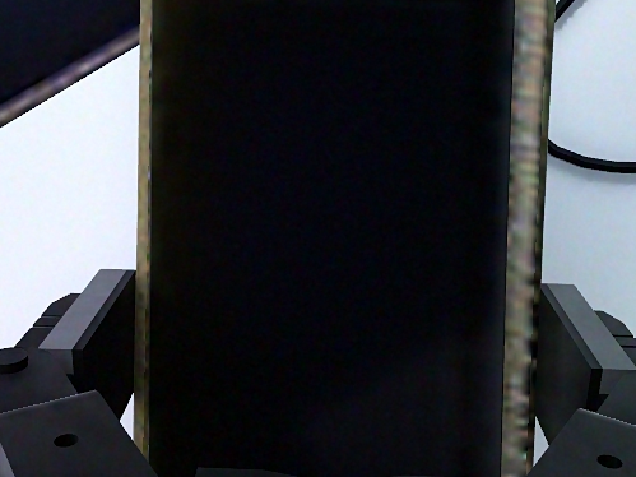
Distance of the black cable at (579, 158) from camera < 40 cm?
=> Yes.
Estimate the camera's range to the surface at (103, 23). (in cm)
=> 21.2
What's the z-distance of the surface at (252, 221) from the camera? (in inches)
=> 5.6
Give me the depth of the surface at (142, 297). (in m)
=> 0.145
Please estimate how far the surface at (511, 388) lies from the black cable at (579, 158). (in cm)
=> 8.4
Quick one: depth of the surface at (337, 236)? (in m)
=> 0.143
